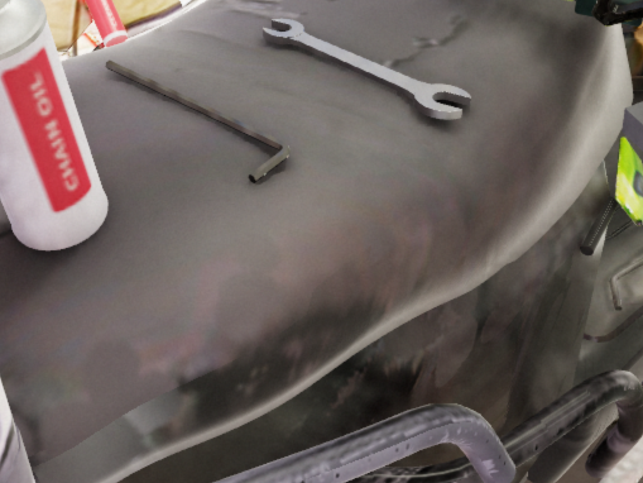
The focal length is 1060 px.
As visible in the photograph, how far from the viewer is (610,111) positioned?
77.9 centimetres

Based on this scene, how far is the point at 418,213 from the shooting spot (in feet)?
1.95

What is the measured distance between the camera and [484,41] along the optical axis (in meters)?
0.71

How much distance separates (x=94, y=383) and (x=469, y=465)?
0.837 ft

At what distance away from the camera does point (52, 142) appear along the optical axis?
484mm

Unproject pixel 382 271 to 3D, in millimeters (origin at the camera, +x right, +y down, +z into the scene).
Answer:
(32, 16, 569)

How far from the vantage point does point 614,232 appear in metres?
1.14

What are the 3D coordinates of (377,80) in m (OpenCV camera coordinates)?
(0.034, -0.100, 0.672)

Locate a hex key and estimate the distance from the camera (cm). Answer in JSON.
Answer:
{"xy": [192, 103], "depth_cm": 61.0}

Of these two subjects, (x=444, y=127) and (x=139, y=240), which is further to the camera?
(x=444, y=127)

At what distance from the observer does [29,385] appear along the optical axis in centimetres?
48.9

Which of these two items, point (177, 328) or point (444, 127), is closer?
point (177, 328)

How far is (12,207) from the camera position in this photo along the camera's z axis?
0.51 metres

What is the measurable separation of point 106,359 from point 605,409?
67.0cm

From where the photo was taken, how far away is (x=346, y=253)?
55.5 centimetres

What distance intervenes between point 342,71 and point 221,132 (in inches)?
4.81

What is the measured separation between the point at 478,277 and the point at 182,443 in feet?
0.74

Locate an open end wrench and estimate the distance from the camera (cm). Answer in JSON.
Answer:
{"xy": [318, 47], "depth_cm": 69.7}
